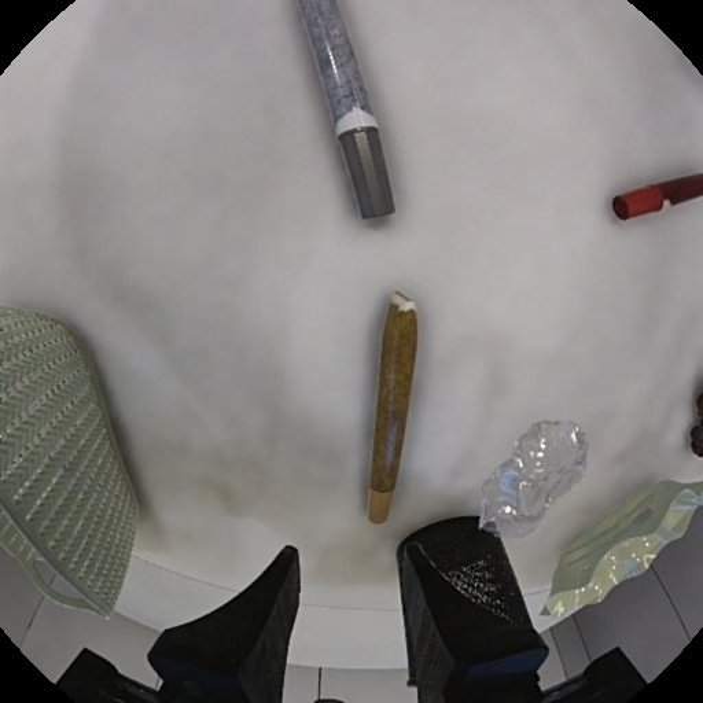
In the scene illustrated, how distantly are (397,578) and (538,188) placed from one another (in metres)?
0.295

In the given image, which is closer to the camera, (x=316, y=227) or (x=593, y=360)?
(x=316, y=227)

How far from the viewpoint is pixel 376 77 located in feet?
0.273

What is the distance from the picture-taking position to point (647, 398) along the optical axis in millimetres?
145

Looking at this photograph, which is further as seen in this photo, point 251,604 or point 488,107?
point 488,107

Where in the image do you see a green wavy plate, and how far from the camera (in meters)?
(603, 567), 0.223 meters

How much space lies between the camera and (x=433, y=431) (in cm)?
14.7

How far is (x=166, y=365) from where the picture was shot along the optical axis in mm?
131

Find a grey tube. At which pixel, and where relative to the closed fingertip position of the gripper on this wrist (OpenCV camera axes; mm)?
(335, 62), offset (-5, -183, -34)

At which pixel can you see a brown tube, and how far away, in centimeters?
(385, 452), 13.3 centimeters

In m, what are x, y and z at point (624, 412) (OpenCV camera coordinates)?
(0.185, 0.042, 0.148)

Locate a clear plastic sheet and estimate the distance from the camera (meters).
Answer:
(537, 451), 0.133 meters

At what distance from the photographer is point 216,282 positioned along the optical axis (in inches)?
4.55

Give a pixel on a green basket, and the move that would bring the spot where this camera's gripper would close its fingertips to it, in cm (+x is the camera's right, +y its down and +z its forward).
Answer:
[28,357], offset (-13.8, -8.5, -2.4)

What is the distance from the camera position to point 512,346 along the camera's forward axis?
12.8cm

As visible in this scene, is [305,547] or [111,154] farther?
[305,547]

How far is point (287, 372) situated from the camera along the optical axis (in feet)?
0.435

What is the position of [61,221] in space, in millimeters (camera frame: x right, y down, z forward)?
(-150, -67, 98)

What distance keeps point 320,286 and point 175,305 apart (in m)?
0.066

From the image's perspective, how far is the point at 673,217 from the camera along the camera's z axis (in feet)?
0.313

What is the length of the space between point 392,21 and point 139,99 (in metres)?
0.112

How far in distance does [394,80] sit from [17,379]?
19.0cm
